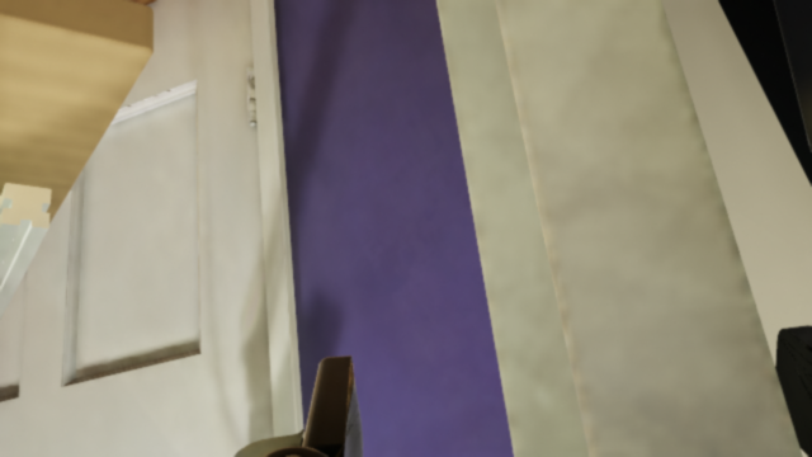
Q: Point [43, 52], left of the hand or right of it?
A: left
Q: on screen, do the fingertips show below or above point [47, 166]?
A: below
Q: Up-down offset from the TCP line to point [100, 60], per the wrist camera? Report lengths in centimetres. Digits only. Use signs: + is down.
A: -5.9
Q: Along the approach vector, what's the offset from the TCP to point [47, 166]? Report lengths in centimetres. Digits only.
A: 27.8
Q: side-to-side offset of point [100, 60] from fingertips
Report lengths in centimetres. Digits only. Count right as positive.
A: -16.9
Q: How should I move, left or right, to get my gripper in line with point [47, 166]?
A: left
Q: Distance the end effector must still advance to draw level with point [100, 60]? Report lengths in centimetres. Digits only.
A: 20.7
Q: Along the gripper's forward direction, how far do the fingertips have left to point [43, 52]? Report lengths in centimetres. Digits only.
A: 19.8
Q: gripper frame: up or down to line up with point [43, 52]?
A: up
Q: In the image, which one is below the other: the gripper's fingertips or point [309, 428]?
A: point [309, 428]
